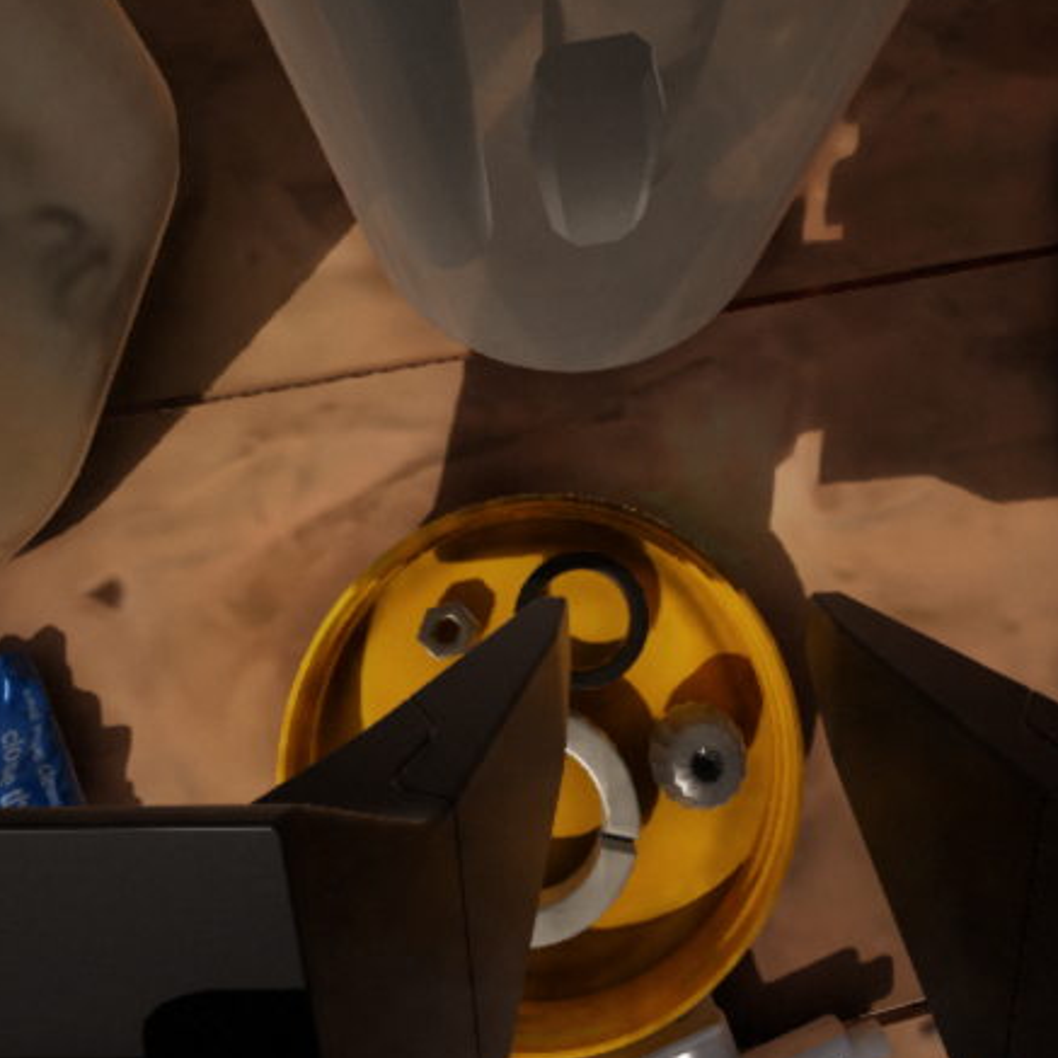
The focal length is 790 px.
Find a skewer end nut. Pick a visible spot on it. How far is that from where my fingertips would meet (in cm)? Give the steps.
Where the fingertips would meet: at (687, 632), depth ≈ 10.9 cm
Skewer end nut: at (688, 754), depth ≈ 13.8 cm
Ahead = object depth - fingertip depth = 13.8 - 10.9 = 2.9 cm
Right of the fingertips ≈ 0.3 cm
Down from the fingertips ≈ 2.9 cm
Total distance = √(ahead² + right² + down²) = √(2.9² + 0.3² + 2.9²) = 4.1 cm
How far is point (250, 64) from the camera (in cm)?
18.3
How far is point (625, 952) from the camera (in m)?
0.143
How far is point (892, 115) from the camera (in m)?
0.191
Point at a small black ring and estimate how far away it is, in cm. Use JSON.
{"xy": [637, 625], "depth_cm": 15.1}
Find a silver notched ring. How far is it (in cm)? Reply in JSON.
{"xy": [618, 792], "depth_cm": 13.9}
